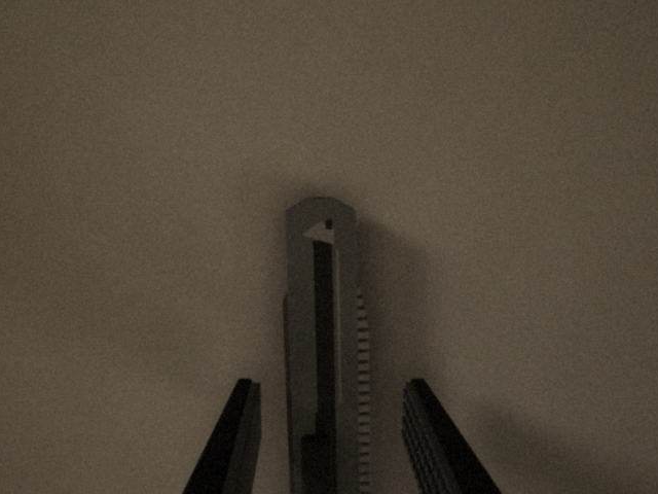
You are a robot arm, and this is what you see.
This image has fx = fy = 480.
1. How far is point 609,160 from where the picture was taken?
16.6 cm.
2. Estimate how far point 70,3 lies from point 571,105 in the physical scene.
16.6 cm.
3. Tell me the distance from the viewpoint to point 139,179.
16.1 cm.
